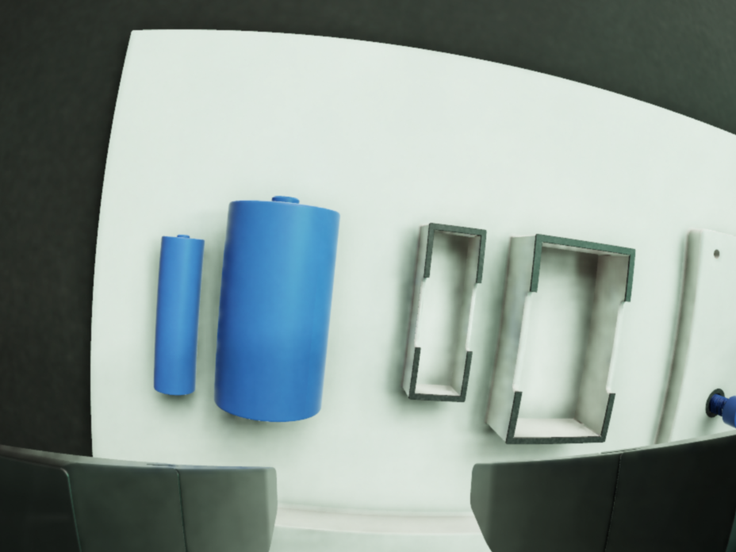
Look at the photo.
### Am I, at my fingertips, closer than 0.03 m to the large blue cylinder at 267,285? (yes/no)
No

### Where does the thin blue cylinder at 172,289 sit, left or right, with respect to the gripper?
left

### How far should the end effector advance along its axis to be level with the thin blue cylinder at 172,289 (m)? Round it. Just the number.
0.04

